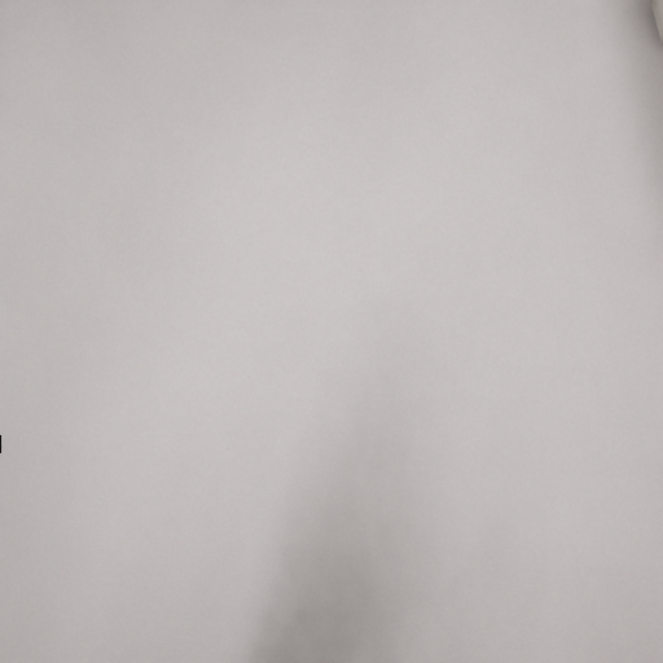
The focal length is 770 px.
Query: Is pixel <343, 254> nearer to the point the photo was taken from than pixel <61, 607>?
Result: no
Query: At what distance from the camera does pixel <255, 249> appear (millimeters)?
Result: 200
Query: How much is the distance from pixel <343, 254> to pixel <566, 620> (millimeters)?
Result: 101
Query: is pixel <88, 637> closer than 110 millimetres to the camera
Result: no
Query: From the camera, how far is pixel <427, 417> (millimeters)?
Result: 184
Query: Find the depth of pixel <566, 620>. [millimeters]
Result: 167
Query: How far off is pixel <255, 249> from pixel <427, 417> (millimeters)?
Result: 62
